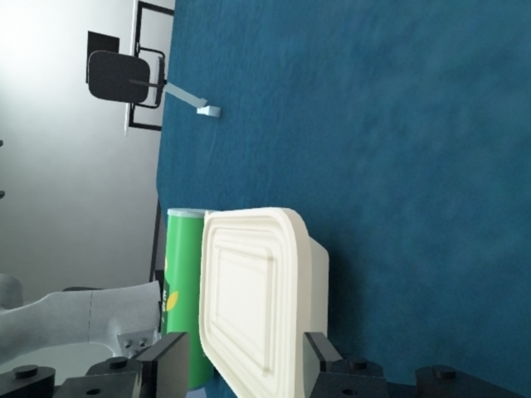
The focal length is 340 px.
Operator: Can you tell me the distance from the gripper's fingers to the point at (377, 157)? Don't use digits.
Robot: five inches
Operator: Which of the point at (213, 125) and the point at (265, 36) is closer to the fingertips?
Robot: the point at (265, 36)
